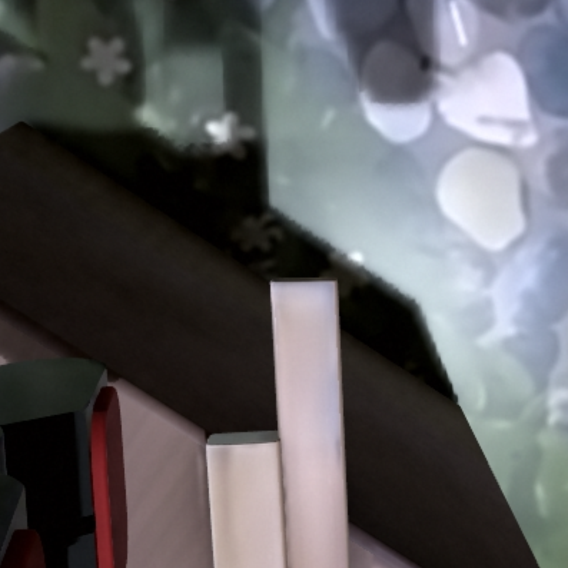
How far would I have to move to get from the surface at (364, 528) to the tan stick located at (258, 498) in a straight line? Give it in inches.
Answer:
1.3
Can you tell if the surface at (282, 522) is more than 9 inches away from the camera? Reply YES or NO.
Answer:
YES
Find the distance between the tan stick located at (258, 498) and the camera. Give it in inches.
Answer:
10.7
Tell me how far into the scene the surface at (96, 432) sits, measured from the camera. Give it in inches.
Answer:
6.9
Estimate the distance from the camera to the surface at (109, 351). Give it in inches.
Answer:
11.5
Which of the surface at (263, 321) or the surface at (255, 538) is the shorter distance from the camera?
Answer:
surface at (255, 538)
